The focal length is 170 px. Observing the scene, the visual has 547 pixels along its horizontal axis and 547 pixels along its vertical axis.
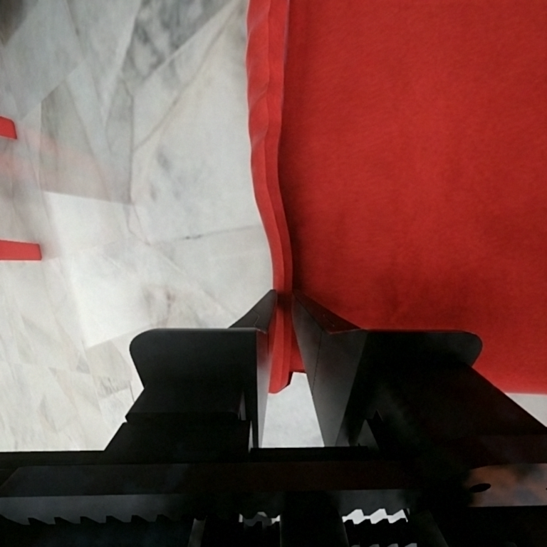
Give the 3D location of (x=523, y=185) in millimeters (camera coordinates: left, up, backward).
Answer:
(-102, 36, -68)

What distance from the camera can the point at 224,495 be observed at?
0.079 feet

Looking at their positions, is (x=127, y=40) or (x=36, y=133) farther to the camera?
(x=36, y=133)

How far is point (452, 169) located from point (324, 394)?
112 millimetres

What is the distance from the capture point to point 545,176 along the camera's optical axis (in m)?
0.065

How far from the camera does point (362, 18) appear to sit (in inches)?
3.44

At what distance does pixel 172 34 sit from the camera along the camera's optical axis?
22.6cm

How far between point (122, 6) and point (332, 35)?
15.28 inches

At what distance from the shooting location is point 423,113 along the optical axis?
76 mm

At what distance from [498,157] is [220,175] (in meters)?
0.250

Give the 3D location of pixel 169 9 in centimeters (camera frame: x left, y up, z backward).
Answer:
(13.8, 35.0, -22.2)

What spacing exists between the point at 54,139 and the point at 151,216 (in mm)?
296

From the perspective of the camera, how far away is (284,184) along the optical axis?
0.109 metres

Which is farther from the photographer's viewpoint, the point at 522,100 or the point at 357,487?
the point at 522,100

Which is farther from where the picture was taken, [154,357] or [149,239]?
[149,239]

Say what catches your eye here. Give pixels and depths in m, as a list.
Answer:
- red stool [6,251]: 0.373 m

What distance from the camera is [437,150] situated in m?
0.077

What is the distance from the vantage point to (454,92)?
0.237 ft
